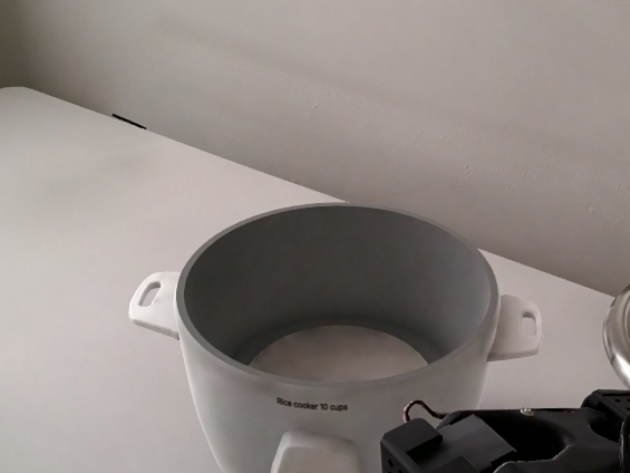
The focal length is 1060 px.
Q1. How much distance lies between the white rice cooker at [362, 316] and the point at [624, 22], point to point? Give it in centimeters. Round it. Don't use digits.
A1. thirty-five centimetres

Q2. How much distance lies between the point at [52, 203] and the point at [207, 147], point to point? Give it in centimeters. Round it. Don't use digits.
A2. twenty-three centimetres

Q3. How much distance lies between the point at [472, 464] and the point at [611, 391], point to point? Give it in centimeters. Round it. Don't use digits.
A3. twelve centimetres

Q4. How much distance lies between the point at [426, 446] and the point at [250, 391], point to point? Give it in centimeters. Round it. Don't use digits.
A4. twenty centimetres

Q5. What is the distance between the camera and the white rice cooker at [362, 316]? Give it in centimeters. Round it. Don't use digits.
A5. eighty-four centimetres

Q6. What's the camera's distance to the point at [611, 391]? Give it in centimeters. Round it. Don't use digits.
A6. fifty-four centimetres

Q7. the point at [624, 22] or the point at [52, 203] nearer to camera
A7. the point at [624, 22]

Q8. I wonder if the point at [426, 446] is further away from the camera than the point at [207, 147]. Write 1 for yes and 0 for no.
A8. 0

